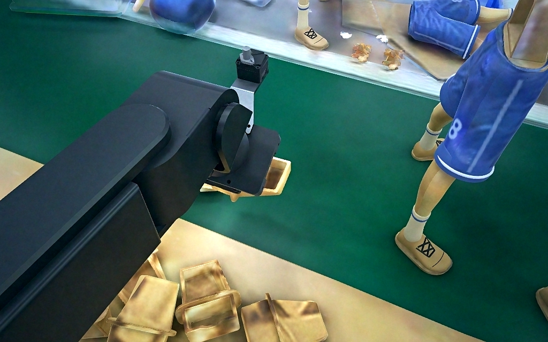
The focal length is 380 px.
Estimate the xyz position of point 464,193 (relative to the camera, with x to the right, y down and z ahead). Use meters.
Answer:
(0.280, 0.033, 0.561)

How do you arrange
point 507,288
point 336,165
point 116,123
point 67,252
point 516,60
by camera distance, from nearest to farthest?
point 67,252, point 116,123, point 516,60, point 507,288, point 336,165

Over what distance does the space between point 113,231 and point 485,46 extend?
1.195 ft

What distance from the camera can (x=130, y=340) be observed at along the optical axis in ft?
1.295

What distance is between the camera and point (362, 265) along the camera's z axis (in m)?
0.493

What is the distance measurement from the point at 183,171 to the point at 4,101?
0.614 metres

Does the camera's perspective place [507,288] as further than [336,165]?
No

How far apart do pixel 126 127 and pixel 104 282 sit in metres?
0.089

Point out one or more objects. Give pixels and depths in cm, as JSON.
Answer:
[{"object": "doll legs", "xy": [510, 60], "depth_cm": 33.1}, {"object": "tan block", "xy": [159, 300], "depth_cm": 41.5}]

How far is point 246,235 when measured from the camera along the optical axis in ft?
1.703

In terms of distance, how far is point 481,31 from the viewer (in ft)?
2.581

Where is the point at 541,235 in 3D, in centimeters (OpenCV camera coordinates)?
(36.4, 8.9, 51.9)

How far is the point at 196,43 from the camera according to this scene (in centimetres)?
78.0

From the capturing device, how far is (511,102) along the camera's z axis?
1.117ft

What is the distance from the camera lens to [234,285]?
0.467 m

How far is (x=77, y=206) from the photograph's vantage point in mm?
189

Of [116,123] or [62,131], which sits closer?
[116,123]

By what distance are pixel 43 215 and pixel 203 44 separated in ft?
2.159
